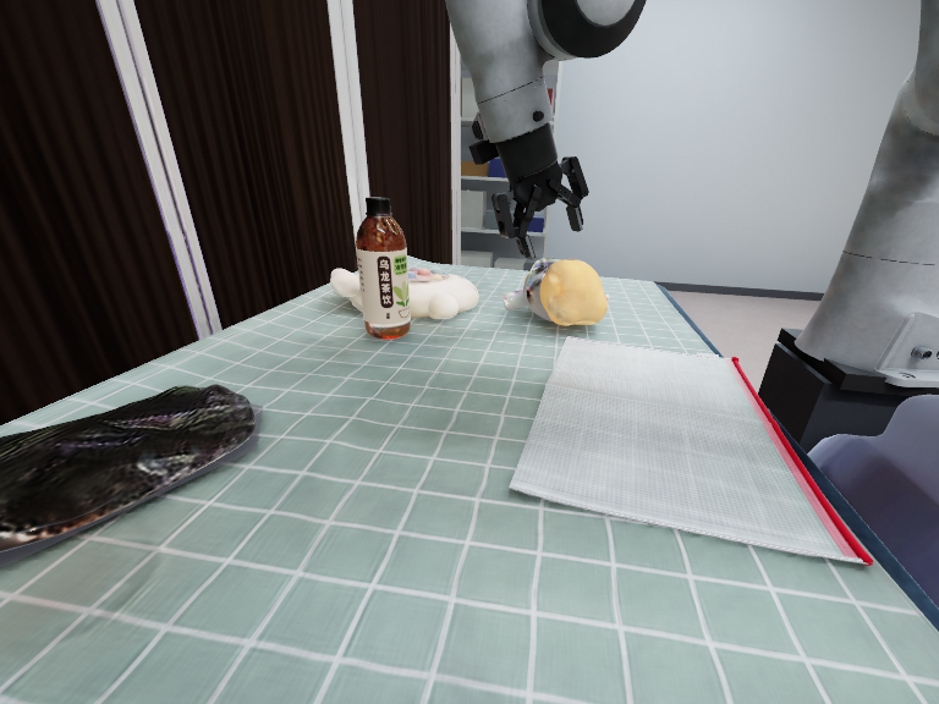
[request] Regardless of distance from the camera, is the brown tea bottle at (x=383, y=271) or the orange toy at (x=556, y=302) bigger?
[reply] brown tea bottle
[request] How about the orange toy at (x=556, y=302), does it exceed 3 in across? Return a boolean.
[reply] True
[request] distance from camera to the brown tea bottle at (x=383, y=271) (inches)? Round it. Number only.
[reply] 20
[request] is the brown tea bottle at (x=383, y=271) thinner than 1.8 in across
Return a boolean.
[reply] False
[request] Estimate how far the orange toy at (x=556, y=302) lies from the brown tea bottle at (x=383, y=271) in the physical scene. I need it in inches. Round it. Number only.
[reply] 10
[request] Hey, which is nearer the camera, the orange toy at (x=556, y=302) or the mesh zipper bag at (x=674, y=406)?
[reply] mesh zipper bag
